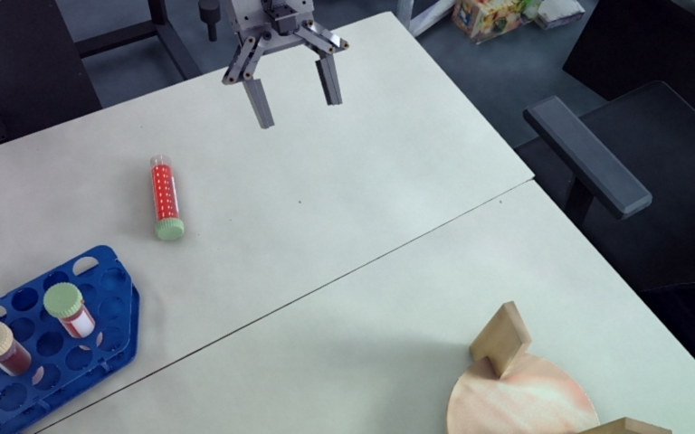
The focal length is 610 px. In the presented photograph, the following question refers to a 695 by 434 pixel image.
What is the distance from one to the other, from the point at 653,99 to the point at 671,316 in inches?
28.82

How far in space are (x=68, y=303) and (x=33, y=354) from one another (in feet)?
0.307

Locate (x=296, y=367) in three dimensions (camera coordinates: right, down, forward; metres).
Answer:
(-0.060, 0.177, 0.721)

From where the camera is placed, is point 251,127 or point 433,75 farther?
point 433,75

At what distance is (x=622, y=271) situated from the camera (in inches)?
46.85

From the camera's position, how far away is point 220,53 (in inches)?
79.85

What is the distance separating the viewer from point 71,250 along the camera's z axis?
2.523 ft

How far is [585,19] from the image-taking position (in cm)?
230.5

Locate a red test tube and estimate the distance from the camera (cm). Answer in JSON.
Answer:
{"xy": [163, 193], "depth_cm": 79.1}

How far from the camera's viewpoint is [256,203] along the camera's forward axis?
0.832 meters

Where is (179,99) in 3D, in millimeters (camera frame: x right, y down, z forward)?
(-249, -175, 913)

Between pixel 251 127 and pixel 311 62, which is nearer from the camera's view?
pixel 251 127

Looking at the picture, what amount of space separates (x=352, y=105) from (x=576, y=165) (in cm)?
40.1

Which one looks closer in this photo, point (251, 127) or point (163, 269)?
point (163, 269)

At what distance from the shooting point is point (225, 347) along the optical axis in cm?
72.5

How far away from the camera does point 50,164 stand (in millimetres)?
832

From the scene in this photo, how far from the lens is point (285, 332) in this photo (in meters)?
0.742

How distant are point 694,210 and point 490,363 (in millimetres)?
830
